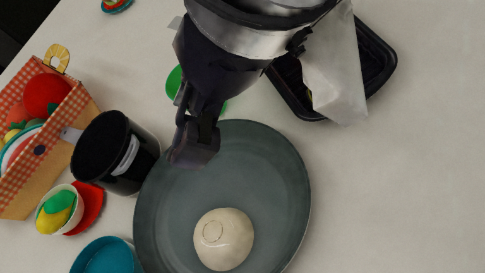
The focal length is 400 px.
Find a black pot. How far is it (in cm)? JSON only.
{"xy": [110, 143], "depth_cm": 64.2}
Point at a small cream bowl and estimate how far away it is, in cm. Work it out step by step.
Pixel: (228, 246)
Edges: (223, 208), (223, 271)
Span in pixels = 271 − 208 = 63 px
Actual span ≈ 7.6 cm
Depth = focal length × actual span / span in pixels = 400 × 7.6 / 63 = 48.3 cm
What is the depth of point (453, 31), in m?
0.533
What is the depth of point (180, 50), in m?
0.294
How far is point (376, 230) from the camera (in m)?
0.452
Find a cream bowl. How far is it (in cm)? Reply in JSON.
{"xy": [72, 224], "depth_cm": 60.1}
